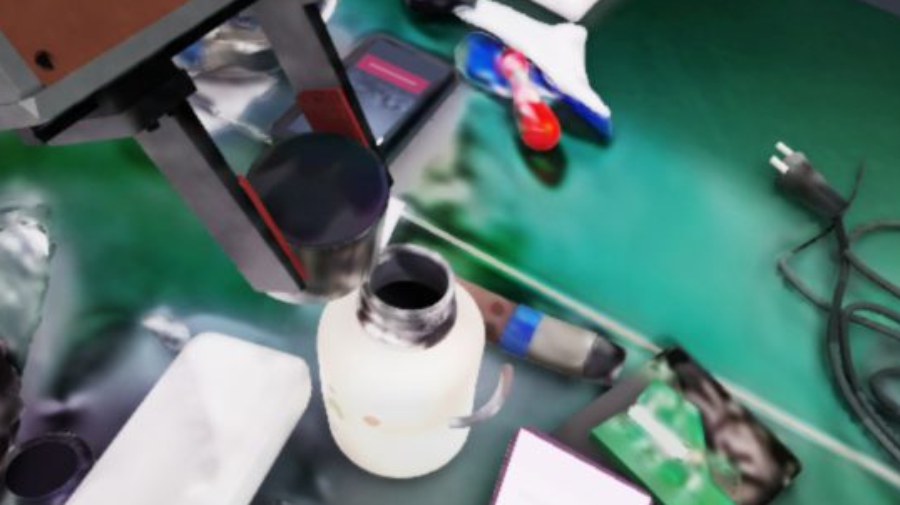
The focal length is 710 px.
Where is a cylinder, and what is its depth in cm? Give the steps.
Location: (347, 189)
Opposite edges: (308, 132), (340, 297)
Apparent size = sqrt((340 - 308)**2 + (297 - 132)**2) = 168 px
True size ~ 6.3 cm
Distance = focal length * true size / apparent size = 710 * 6.3 / 168 = 26.6 cm
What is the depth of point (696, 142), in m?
0.602
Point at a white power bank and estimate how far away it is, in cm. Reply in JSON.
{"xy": [134, 500], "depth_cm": 31.2}
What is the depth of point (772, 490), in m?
0.394
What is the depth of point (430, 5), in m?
0.629
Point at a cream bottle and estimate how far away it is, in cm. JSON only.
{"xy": [410, 397], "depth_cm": 31.1}
